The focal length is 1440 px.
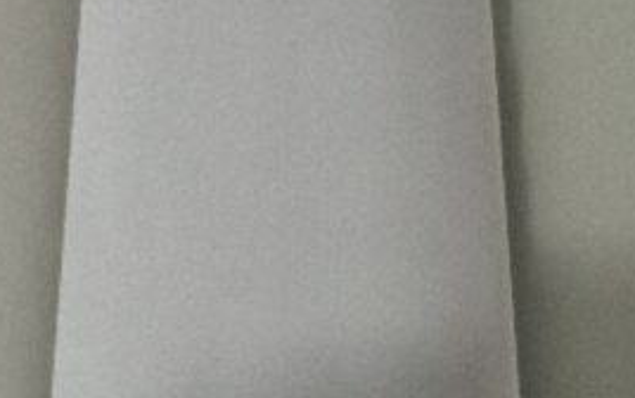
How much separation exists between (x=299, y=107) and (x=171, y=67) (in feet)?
0.049

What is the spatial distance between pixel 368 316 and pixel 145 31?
0.042m

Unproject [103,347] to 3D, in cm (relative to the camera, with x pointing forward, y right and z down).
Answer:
(14.1, -2.1, 1.5)

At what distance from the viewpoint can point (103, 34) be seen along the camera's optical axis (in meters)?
0.160

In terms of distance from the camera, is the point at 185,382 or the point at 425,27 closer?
the point at 185,382

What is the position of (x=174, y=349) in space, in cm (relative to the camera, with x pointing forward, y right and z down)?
(13.8, -1.4, 1.4)

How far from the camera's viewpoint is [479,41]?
161mm

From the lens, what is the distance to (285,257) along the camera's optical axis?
141 mm

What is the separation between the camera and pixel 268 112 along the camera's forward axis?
0.149m

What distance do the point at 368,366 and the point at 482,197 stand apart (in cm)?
2.5

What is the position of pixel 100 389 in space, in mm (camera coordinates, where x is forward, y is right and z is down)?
(139, -21, 18)

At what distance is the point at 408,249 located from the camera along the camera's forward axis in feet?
0.467

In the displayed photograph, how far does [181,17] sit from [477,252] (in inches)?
1.61

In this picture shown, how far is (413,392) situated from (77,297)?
0.119ft

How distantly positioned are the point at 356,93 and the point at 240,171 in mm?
15

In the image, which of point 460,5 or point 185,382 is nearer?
point 185,382

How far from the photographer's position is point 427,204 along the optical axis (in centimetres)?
14.6

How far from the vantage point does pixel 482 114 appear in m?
0.156

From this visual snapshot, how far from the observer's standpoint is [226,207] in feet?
0.473

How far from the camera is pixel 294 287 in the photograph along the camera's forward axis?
0.140 meters
